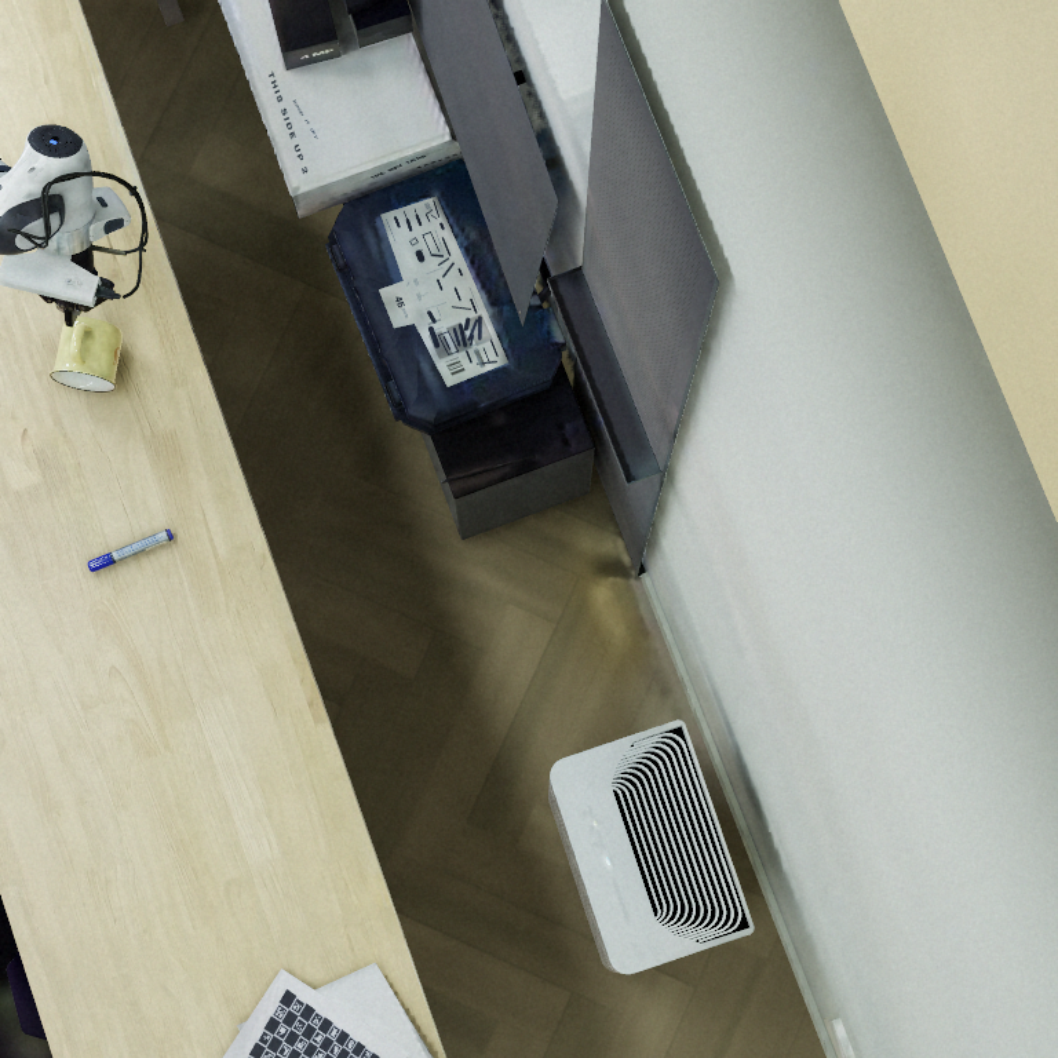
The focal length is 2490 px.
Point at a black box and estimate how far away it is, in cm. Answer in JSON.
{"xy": [520, 462], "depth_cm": 389.7}
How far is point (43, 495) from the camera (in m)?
3.594
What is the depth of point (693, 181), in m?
2.418
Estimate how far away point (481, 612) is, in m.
4.253
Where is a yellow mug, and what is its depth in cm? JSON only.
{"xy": [94, 338], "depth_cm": 354.4}
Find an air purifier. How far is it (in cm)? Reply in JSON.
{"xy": [631, 784], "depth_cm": 373.4}
